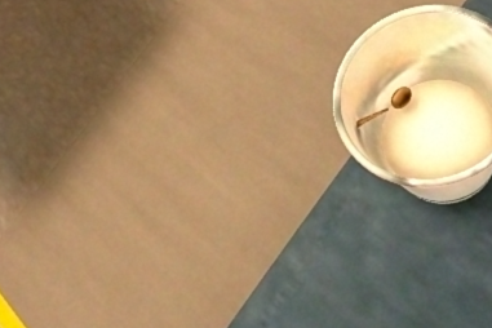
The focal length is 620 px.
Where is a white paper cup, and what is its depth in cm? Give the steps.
Pixel: (455, 120)
Endpoints: (378, 176), (484, 16)
Span in the image = √((484 - 378)² + (176 - 16)²) = 192 px
Real span ≈ 7.6 cm
Distance from the camera = focal length · real span / span in the image = 620 · 7.6 / 192 = 24.5 cm
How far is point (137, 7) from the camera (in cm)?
140.8
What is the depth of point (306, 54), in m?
1.216
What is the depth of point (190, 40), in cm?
132.7
